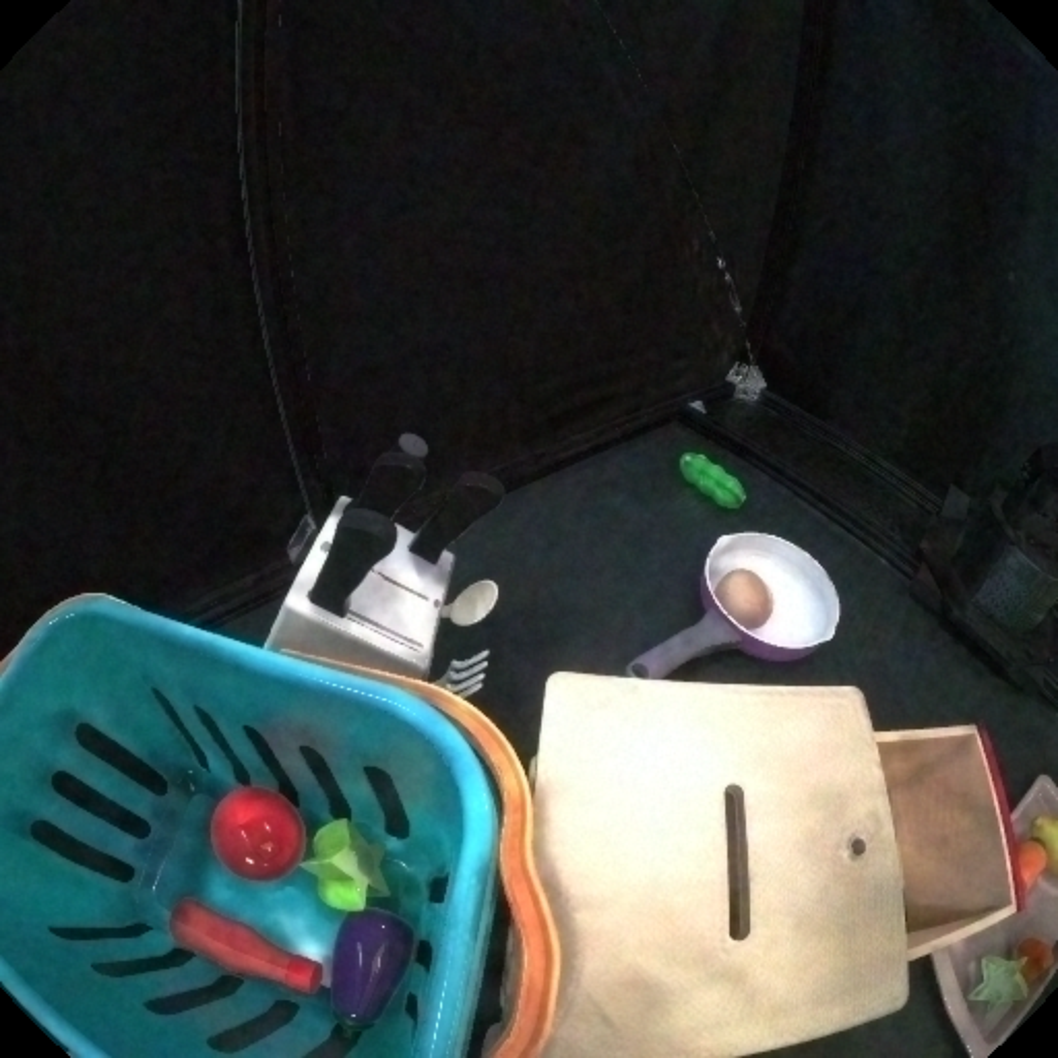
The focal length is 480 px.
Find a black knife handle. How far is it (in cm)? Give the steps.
Location: (393, 472)
Edge pixels: (369, 475), (412, 495)
Size in the image = √((412 - 369)² + (495 - 475)²) = 47 px
Real size ≈ 1.8 cm
Distance from the camera = focal length × real size / size in the image = 480 × 1.8 / 47 = 18.4 cm
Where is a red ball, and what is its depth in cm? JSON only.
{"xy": [249, 819], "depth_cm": 17.6}
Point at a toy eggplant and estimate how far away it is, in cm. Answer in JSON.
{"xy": [387, 953], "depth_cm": 14.8}
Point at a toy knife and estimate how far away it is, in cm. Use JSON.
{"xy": [463, 505], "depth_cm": 20.0}
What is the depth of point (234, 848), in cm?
16.6
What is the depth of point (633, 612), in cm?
34.6
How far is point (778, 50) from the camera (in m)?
0.306
